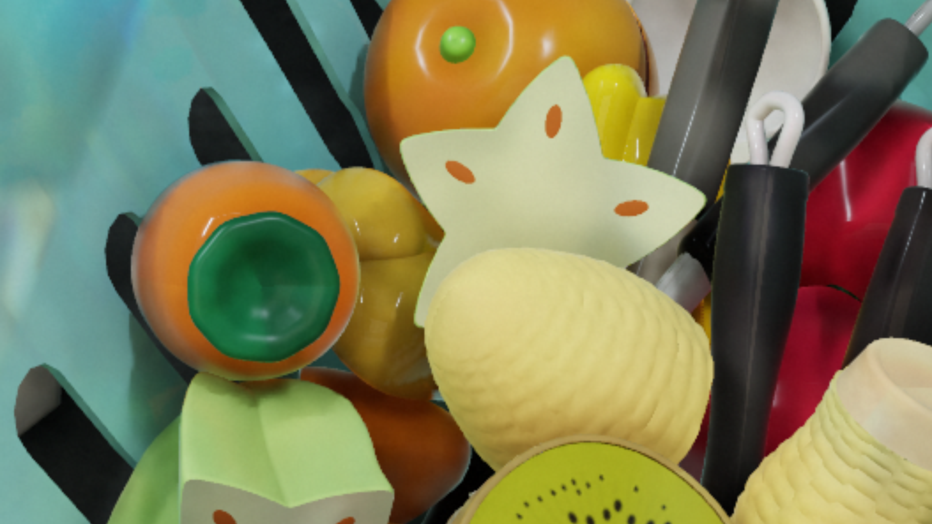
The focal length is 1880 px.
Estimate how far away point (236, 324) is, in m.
0.278
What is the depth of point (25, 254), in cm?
27.5
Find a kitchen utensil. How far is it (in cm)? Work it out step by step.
Pixel: (764, 227)
Edges: (711, 298), (794, 309)
Size in the image = sqrt((794 - 711)^2 + (309 - 298)^2) = 84 px
Physical size: about 1.3 cm
Depth = focal length * physical size / size in the image = 1880 * 1.3 / 84 = 29.1 cm
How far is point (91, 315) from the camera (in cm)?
29.1
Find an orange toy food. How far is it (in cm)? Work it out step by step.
Pixel: (252, 305)
Edges: (130, 270), (360, 270)
Size in the image = 360 - 130 = 230 px
Physical size: about 3.7 cm
Depth = focal length * physical size / size in the image = 1880 * 3.7 / 230 = 30.2 cm
